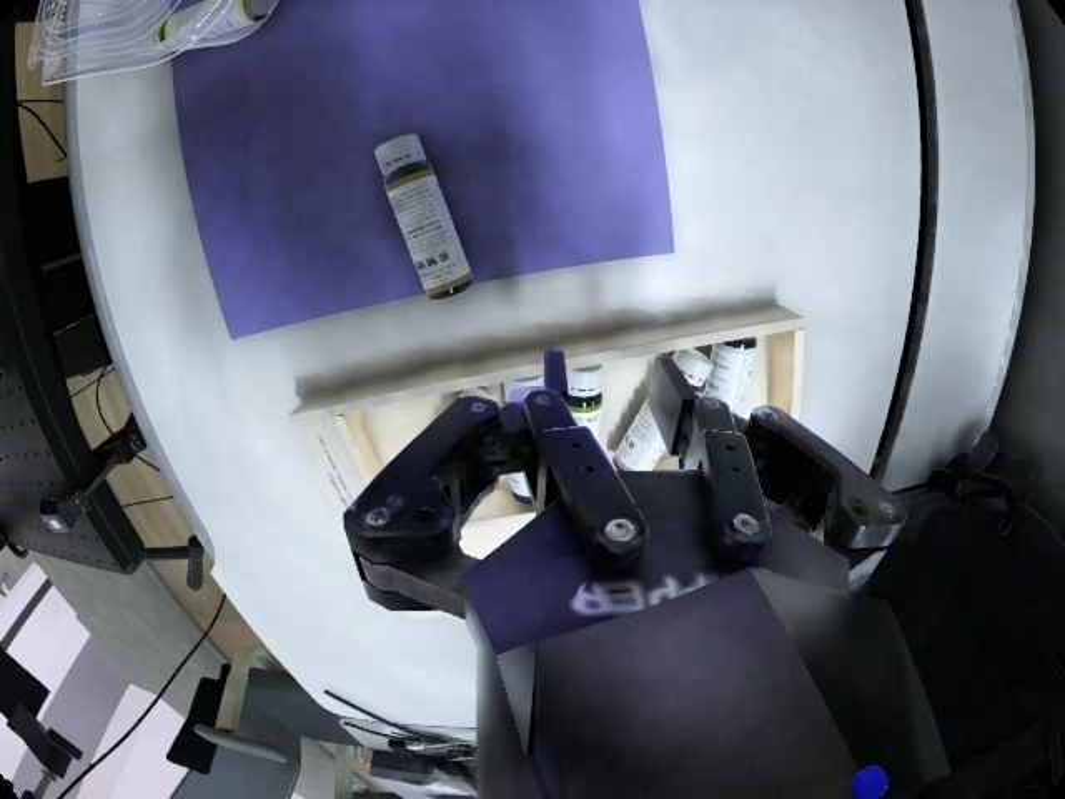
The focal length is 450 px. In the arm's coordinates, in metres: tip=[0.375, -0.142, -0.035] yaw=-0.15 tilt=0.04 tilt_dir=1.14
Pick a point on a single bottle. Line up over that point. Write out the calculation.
Single bottle: pixel (433, 215)
Spot straight below the gripper: (587, 325)
Error right in the picture ≈ -0.074 m
Error up in the picture ≈ 0.058 m
Picture right, in the arm's axes = (cos(yaw), sin(yaw)) = (cos(-0.15), sin(-0.15)) = (0.989, -0.149)
Picture up, in the arm's axes = (-sin(yaw), cos(yaw)) = (0.149, 0.989)
Move = error right × picture right + error up × picture up = -0.074 × (0.989, -0.149) + 0.058 × (0.149, 0.989) = (-0.065, 0.068) m
Goal = tip + move = (0.375, -0.142) + (-0.065, 0.068) = (0.310, -0.074) m
Length of the move = √((-0.065)² + 0.068²) = 0.094 m
Lined up before the move (within 0.02 m)? 0.094 ≥ 0.02, so no
